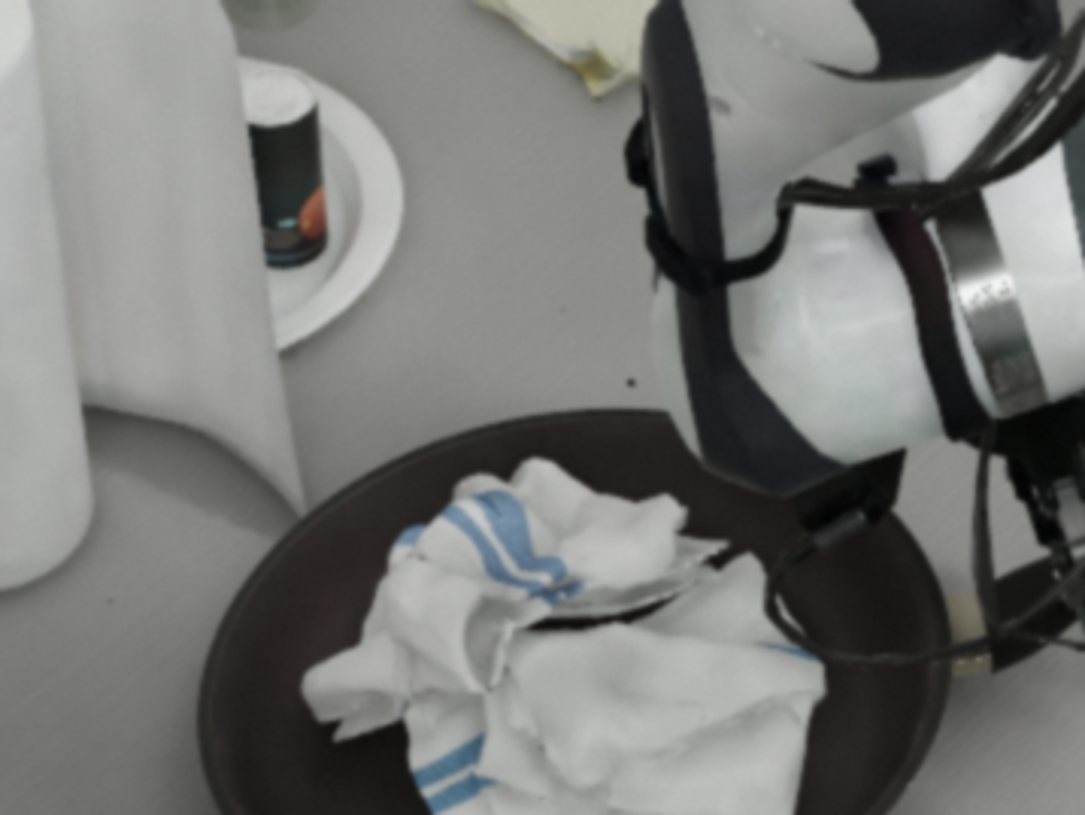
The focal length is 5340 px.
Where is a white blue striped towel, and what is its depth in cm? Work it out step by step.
Pixel: (586, 761)
Endpoints: (430, 814), (823, 685)
Size in pixels = √((823 − 430)² + (814 − 685)²) = 414 px
True size ≈ 16.8 cm
Distance from the camera = focal length × true size ÷ size in pixels = 5340 × 16.8 ÷ 414 = 216.7 cm
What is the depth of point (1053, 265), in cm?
189.3
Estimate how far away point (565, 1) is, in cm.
260.6
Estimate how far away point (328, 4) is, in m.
2.63
